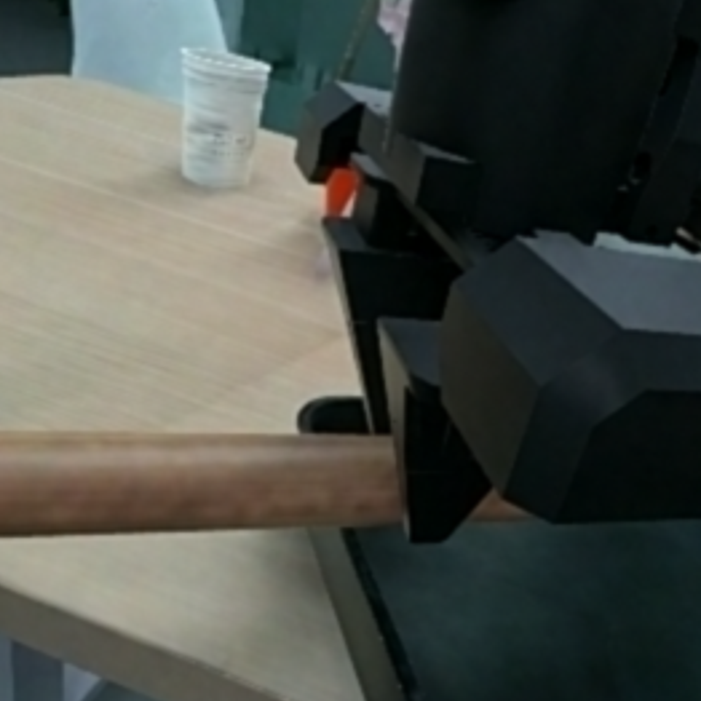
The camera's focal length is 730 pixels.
the wooden rolling pin at (143, 485) camera distance (meters): 0.176
depth to the white cup at (210, 86) (meters): 0.613
true distance the wooden rolling pin at (143, 485) to point (456, 111) (meters): 0.110
farther-by point (595, 664) vs point (456, 111) (meters): 0.094
dist point (65, 124) to the white cup at (210, 86) (meters): 0.201
excess range of point (94, 94) relative to point (188, 466) (meters): 0.697
